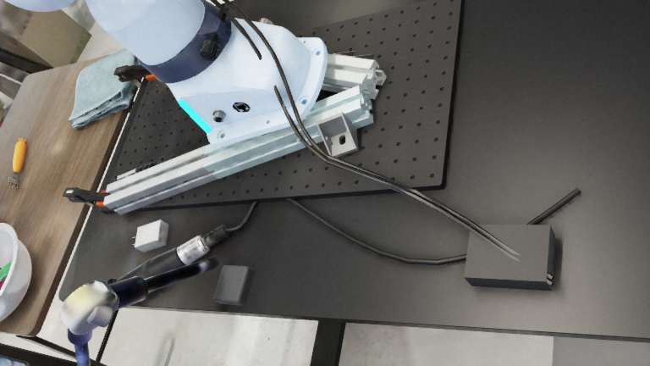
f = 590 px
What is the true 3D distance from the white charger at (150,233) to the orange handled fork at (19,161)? approx 56.9 centimeters
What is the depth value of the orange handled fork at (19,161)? 129.1 centimeters, roughly.
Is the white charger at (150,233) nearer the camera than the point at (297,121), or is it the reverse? The nearer one is the point at (297,121).
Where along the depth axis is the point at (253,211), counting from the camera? Maybe 84.4 centimeters.
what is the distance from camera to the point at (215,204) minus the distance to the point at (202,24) It's 14.6 centimeters deeper.
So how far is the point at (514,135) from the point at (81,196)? About 72.0 centimeters.
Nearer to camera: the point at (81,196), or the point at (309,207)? The point at (309,207) is closer.
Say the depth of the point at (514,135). Looks like 69.5 centimeters.
